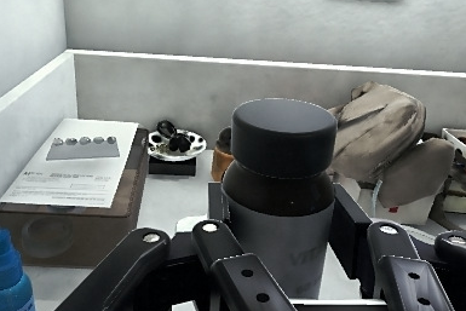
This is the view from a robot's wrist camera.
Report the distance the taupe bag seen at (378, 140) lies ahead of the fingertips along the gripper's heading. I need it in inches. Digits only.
10.2

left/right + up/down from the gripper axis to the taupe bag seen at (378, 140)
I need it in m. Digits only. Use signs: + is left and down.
(-0.168, 0.052)

